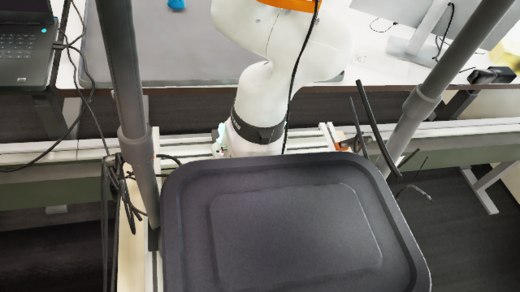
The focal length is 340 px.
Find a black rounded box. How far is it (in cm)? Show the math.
Pixel: (485, 76)
Edge pixels: (468, 77), (496, 77)
Apparent size = 496 − 468 = 28 px
True size ≈ 9.7 cm
Depth = focal length × true size ÷ apparent size = 340 × 9.7 ÷ 28 = 117.8 cm
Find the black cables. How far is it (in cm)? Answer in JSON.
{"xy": [130, 222], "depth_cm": 63.0}
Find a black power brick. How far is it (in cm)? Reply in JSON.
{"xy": [509, 74], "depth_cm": 127.7}
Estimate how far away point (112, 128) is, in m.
1.752
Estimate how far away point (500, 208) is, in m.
1.904
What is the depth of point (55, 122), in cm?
141.2
